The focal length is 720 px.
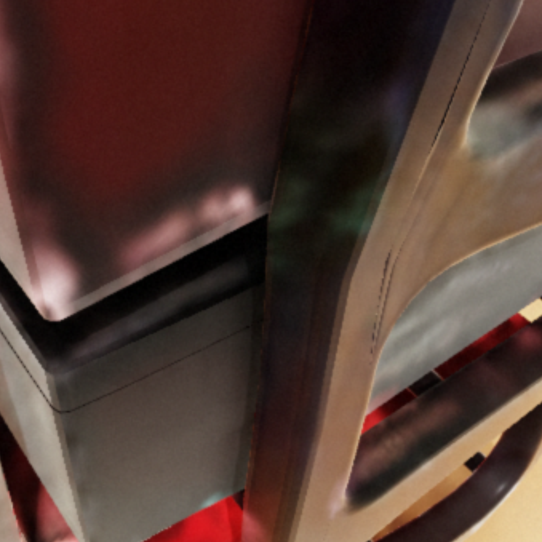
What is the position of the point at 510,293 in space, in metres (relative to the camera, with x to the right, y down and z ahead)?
(0.103, 0.009, 0.319)

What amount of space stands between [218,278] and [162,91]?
0.242ft

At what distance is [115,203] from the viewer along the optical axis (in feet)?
0.363

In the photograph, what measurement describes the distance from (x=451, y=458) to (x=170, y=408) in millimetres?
150

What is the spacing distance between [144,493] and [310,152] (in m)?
0.143

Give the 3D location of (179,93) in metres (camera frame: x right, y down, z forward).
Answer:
(-0.014, -0.026, 0.105)

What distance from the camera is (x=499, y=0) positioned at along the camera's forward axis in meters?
0.102

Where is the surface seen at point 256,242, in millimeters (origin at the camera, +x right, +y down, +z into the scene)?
(-4, -7, 181)

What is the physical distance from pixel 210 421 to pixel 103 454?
0.117 ft

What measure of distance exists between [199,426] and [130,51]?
0.452 feet

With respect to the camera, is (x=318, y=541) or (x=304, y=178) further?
(x=318, y=541)

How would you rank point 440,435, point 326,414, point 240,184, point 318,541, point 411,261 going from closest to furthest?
point 240,184 < point 411,261 < point 326,414 < point 318,541 < point 440,435

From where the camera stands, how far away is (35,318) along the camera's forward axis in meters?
0.155

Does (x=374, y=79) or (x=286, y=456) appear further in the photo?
(x=286, y=456)

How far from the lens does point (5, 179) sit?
9.6 centimetres

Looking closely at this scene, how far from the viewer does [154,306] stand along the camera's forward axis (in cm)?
16.2

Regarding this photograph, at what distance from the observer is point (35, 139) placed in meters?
0.092

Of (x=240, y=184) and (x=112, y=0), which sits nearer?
(x=112, y=0)

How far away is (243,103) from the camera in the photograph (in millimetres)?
117

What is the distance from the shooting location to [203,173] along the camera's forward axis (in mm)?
122

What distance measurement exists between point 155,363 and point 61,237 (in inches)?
2.73

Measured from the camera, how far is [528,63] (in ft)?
0.531

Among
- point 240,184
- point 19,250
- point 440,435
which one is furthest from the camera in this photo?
point 440,435
